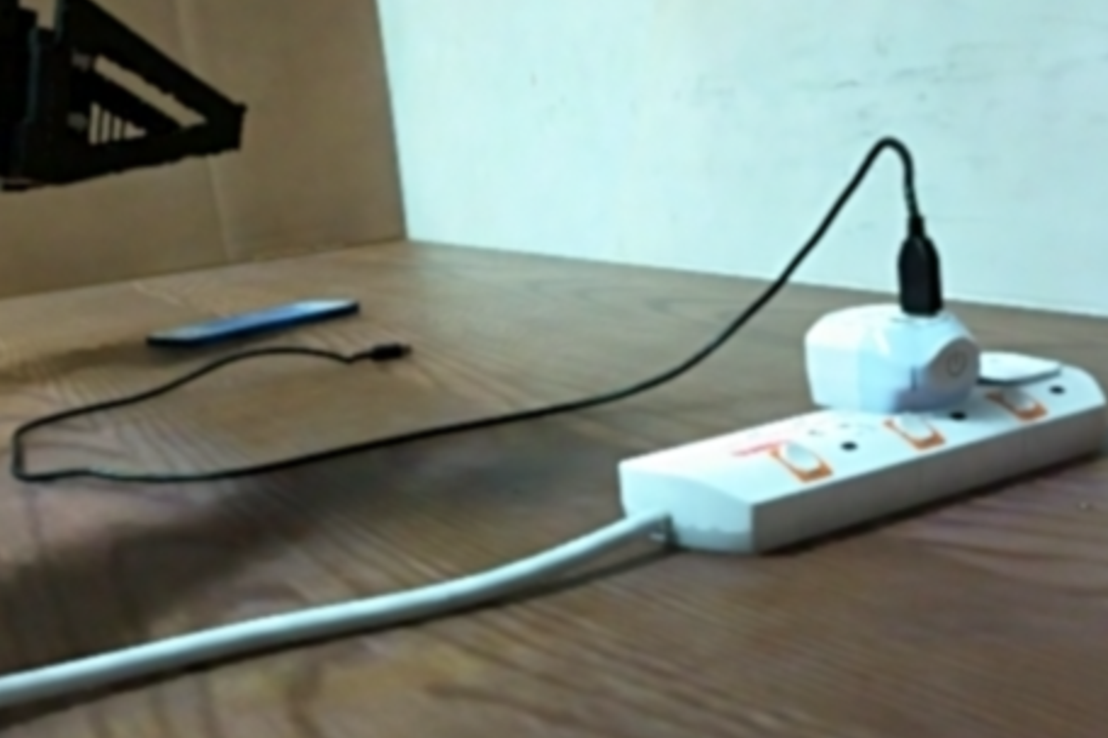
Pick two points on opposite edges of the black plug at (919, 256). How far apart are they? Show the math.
Real span ≈ 3.8 cm
Edge pixels: (919, 216), (919, 318)
Apparent span = 318 - 216 = 102 px
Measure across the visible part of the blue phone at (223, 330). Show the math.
Real span ≈ 16.7 cm
Edge pixels: (148, 346), (359, 302)
Apparent span = √((359 - 148)² + (346 - 302)²) = 216 px
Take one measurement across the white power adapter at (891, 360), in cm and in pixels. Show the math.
Real span ≈ 6.6 cm
Edge pixels: (807, 360), (981, 360)
Apparent span = 981 - 807 = 174 px
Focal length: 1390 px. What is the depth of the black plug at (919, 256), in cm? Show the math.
Depth = focal length × real span / apparent span = 1390 × 3.8 / 102 = 51.8 cm
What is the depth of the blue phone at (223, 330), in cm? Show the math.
Depth = focal length × real span / apparent span = 1390 × 16.7 / 216 = 107.5 cm
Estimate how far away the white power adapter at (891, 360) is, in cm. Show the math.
Depth = focal length × real span / apparent span = 1390 × 6.6 / 174 = 52.7 cm
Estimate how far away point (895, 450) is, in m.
0.500
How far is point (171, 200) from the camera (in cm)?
154.8
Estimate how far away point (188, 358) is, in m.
0.993
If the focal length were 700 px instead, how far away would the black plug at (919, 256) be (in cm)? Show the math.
Depth = focal length × real span / apparent span = 700 × 3.8 / 102 = 26.1 cm
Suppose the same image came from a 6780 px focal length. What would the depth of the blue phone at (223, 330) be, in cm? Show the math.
Depth = focal length × real span / apparent span = 6780 × 16.7 / 216 = 524.2 cm
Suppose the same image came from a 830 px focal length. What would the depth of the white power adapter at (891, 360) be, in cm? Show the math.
Depth = focal length × real span / apparent span = 830 × 6.6 / 174 = 31.5 cm
